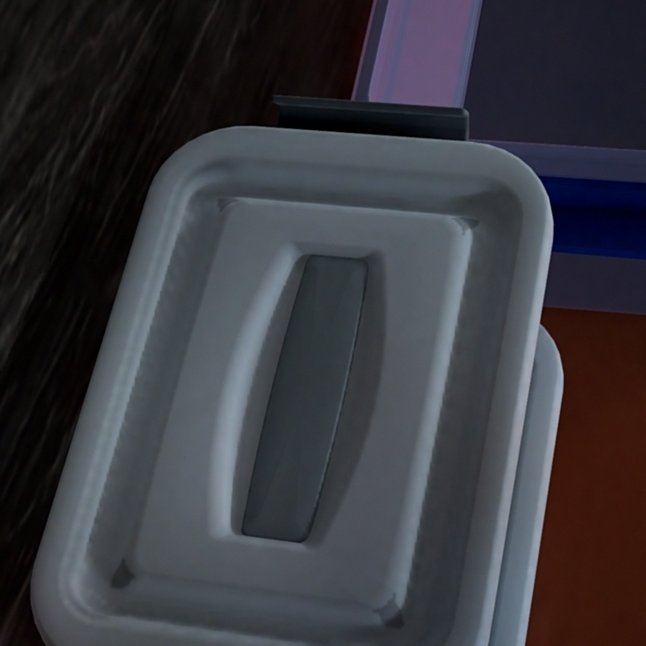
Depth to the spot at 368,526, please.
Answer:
595 mm, roughly.
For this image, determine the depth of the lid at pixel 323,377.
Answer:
632 mm.
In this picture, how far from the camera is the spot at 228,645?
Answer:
I'd say 579 mm.
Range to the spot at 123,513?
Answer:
Roughly 619 mm.
